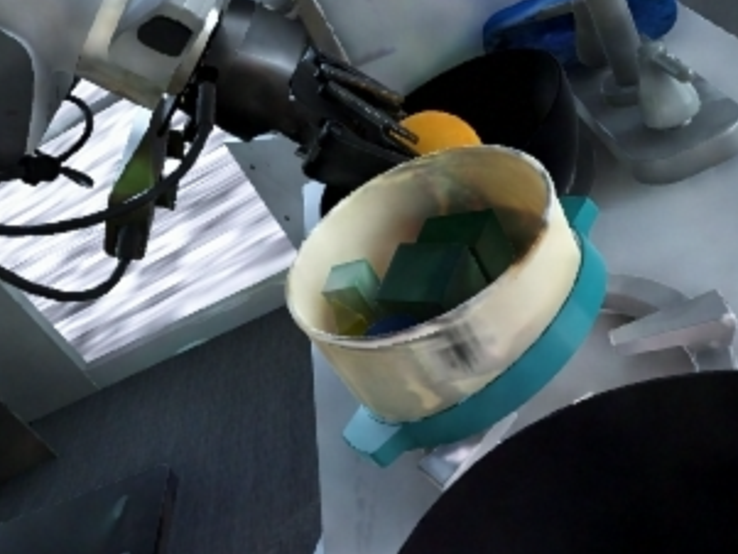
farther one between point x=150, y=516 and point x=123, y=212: point x=150, y=516
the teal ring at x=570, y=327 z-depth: 31.3 cm
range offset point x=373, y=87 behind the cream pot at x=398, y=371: 15.5 cm
